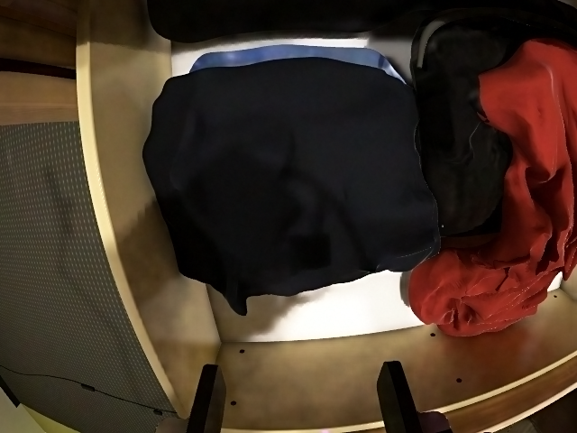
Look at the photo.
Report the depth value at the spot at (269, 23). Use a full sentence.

In this image, the depth of the spot at (269, 23) is roughly 189mm.

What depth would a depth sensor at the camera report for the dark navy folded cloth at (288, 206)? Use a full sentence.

From where the picture was taken, the dark navy folded cloth at (288, 206) is about 211mm away.

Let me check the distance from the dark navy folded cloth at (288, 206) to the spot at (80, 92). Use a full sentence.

The direct distance between the dark navy folded cloth at (288, 206) and the spot at (80, 92) works out to 166mm.

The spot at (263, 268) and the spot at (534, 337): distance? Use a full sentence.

Taking depth into account, the spot at (263, 268) and the spot at (534, 337) are 367mm apart.

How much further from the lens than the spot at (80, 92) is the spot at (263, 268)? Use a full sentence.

From the viewpoint, the spot at (263, 268) is farther than the spot at (80, 92) by approximately 107mm.

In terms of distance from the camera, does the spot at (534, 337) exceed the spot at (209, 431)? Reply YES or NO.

YES

